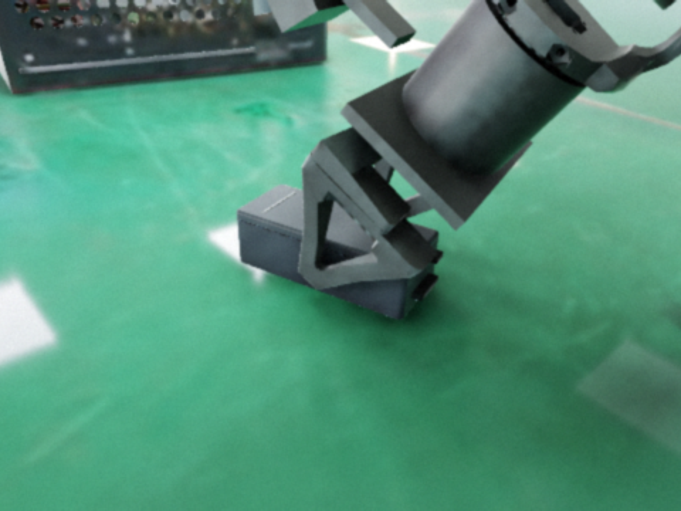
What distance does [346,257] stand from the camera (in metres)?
0.29

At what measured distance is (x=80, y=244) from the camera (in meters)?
0.35

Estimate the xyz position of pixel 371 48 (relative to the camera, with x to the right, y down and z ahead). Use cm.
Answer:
(4.3, -28.9, 80.6)

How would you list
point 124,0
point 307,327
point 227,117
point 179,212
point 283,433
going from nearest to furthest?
point 283,433 < point 307,327 < point 179,212 < point 227,117 < point 124,0

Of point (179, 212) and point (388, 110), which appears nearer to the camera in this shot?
point (388, 110)

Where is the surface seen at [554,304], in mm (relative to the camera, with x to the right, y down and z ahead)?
(116, 27, 308)

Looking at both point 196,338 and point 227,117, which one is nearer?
point 196,338

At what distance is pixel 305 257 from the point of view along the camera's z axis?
290 millimetres

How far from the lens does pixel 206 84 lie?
2.062ft

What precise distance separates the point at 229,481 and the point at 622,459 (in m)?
0.15

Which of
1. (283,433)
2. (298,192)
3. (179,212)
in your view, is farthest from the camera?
(179,212)

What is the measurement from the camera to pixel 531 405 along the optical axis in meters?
0.24

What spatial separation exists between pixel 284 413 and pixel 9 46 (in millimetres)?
491

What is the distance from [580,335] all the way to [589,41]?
0.14m

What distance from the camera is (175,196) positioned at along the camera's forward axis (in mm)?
403

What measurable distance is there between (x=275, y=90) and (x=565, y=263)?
1.281 feet

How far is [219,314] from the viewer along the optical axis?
29.5cm

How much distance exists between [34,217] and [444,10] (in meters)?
0.96

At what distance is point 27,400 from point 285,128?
33.8 cm

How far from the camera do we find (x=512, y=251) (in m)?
0.35

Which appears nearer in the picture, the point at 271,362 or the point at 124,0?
the point at 271,362

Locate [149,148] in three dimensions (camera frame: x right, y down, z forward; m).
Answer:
(-0.152, -0.086, 0.473)

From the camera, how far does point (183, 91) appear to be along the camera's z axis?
60.4 cm
